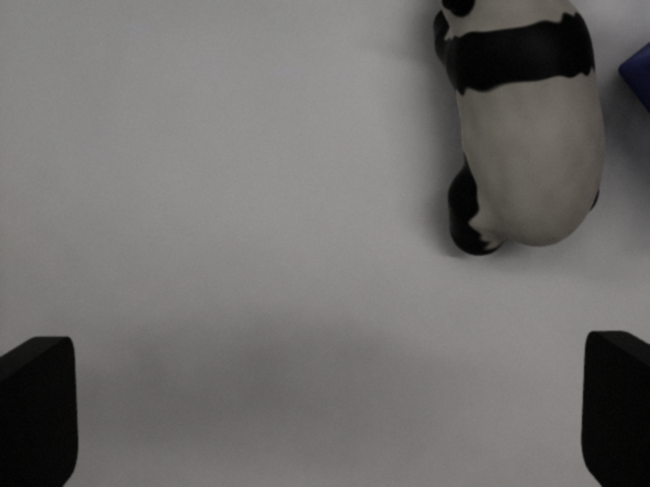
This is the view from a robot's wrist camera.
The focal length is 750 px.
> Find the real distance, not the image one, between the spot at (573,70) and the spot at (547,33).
1.1 cm
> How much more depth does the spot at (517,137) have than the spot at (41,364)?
7.5 cm
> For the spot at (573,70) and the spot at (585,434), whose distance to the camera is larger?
the spot at (573,70)
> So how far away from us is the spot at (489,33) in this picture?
17.7 cm
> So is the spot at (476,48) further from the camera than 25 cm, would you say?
no
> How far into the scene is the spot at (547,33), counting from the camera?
17.3 cm
